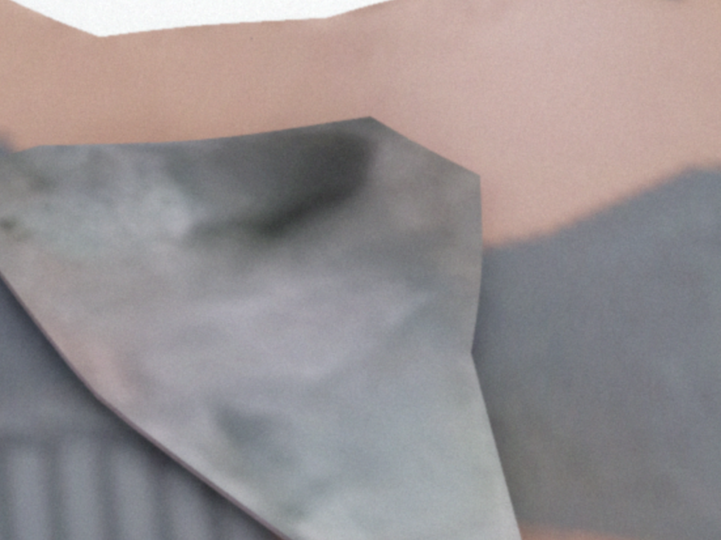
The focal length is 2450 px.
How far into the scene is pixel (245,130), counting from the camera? 45.5 cm
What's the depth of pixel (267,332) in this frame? 41.8 cm
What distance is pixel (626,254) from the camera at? 44.7 cm
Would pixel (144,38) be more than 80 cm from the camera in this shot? no
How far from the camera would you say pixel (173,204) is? 43.6 cm
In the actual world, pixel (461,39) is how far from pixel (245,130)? 5.3 cm
